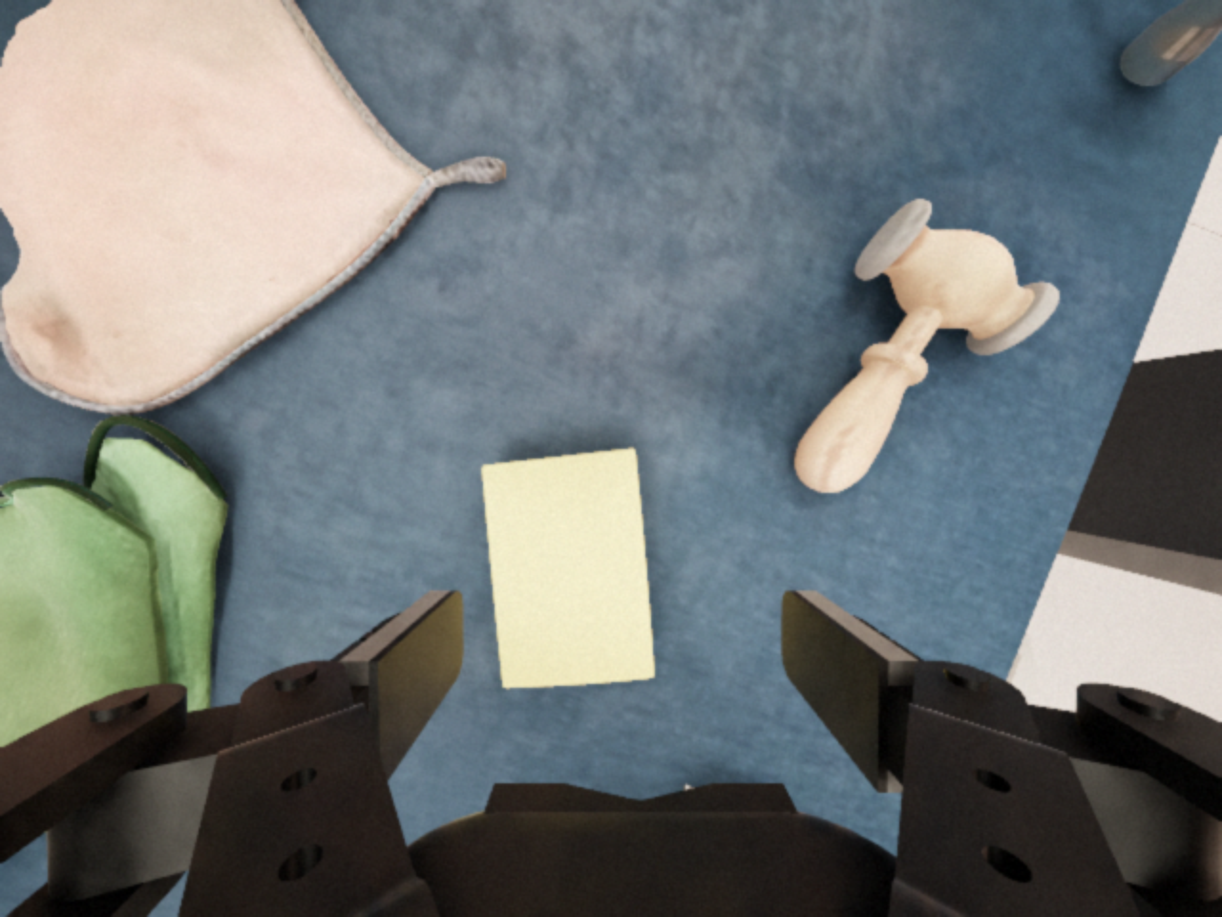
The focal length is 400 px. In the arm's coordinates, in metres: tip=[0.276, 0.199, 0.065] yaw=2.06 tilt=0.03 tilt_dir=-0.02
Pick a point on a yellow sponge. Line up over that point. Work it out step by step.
Yellow sponge: pixel (596, 554)
Going straight down, the gripper lands at: (619, 554)
Gap right in the picture ≈ -0.010 m
Gap up in the picture ≈ 0.000 m
Picture right, in the arm's axes = (cos(yaw), sin(yaw)) = (cos(2.06), sin(2.06)) = (-0.470, 0.883)
Picture up, in the arm's axes = (-sin(yaw), cos(yaw)) = (-0.883, -0.470)
Move = gap right * picture right + gap up * picture up = -0.010 * (-0.470, 0.883) + 0.000 * (-0.883, -0.470) = (0.005, -0.009) m
Goal = tip + move = (0.276, 0.199) + (0.005, -0.009) = (0.281, 0.190) m
Length of the move = sqrt(0.005^2 + (-0.009)^2) = 0.010 m
Lined up already (within 0.02 m)? 0.010 < 0.02, so yes
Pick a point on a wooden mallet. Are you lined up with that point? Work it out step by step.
Wooden mallet: pixel (949, 262)
Going straight down, the gripper lands at: (619, 554)
Gap right in the picture ≈ 0.131 m
Gap up in the picture ≈ 0.118 m
Picture right, in the arm's axes = (cos(yaw), sin(yaw)) = (cos(2.06), sin(2.06)) = (-0.470, 0.883)
Picture up, in the arm's axes = (-sin(yaw), cos(yaw)) = (-0.883, -0.470)
Move = gap right * picture right + gap up * picture up = 0.131 * (-0.470, 0.883) + 0.118 * (-0.883, -0.470) = (-0.166, 0.060) m
Goal = tip + move = (0.276, 0.199) + (-0.166, 0.060) = (0.110, 0.259) m
Length of the move = sqrt((-0.166)^2 + 0.060^2) = 0.177 m
Lined up (within 0.02 m)? 0.177 >= 0.02, so no
